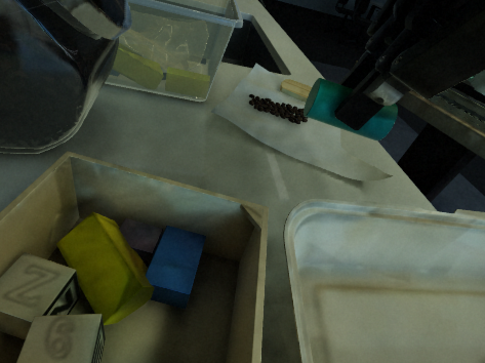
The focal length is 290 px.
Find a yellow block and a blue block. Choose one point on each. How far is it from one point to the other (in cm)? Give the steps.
Yellow block: at (119, 290), depth ≈ 15.6 cm
Blue block: at (174, 290), depth ≈ 16.6 cm
Difference across the image ≈ 2.9 cm
Depth difference = 16.6 − 15.6 = 1.0 cm
Total distance = √(difference across the image² + depth difference²) = √(2.9² + 1.0²) = 3.1 cm
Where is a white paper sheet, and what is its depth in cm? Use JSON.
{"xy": [237, 108], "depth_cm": 41.1}
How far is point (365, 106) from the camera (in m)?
0.19
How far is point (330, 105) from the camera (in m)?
0.20
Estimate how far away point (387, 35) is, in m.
0.19
